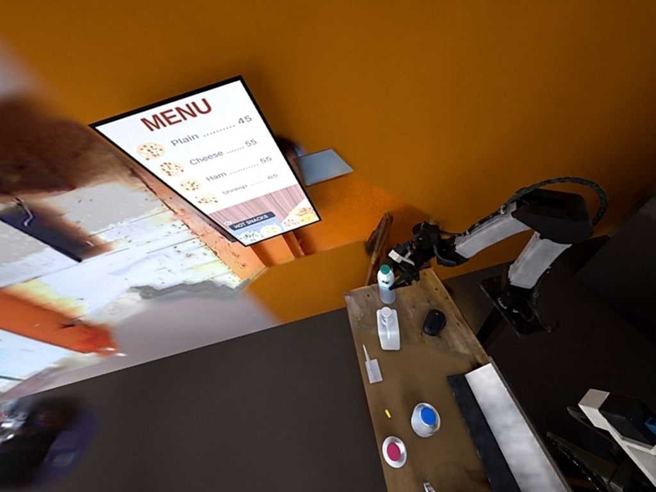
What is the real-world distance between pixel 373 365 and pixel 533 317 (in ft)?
1.627

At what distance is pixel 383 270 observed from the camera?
632mm

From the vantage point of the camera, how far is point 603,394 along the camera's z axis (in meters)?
0.251

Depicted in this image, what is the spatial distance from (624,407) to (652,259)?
2.003 meters

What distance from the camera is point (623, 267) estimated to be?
4.864 feet

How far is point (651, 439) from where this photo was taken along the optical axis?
0.214 meters

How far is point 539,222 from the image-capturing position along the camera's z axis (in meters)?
0.445

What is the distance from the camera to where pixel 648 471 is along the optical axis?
0.728 feet

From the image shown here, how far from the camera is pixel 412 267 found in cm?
66.5

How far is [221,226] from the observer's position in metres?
1.123

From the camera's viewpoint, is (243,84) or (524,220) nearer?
(524,220)

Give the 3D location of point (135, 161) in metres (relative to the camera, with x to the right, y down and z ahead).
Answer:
(-0.740, -0.326, 0.838)

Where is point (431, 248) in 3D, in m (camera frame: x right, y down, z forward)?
(0.324, 0.007, 0.684)

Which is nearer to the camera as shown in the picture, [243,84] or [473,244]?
[473,244]

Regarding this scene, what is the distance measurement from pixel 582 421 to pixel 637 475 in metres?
0.093

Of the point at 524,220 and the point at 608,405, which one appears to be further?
the point at 524,220
